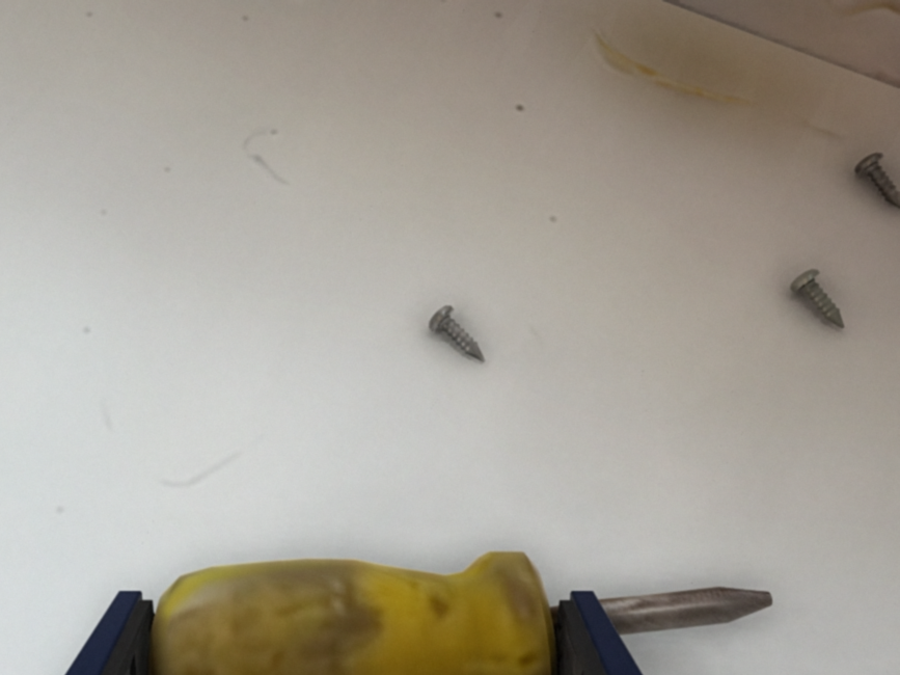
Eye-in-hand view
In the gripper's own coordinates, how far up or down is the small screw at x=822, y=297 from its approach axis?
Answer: That's 0.049 metres up, gripper frame.
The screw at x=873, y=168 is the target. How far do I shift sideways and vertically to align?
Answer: Move 0.122 metres to the right and 0.076 metres up.
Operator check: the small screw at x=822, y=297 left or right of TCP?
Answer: The small screw at x=822, y=297? right.
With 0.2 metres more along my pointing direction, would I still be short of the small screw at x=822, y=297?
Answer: no
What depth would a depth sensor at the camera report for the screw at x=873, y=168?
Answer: I'd estimate 0.228 metres.
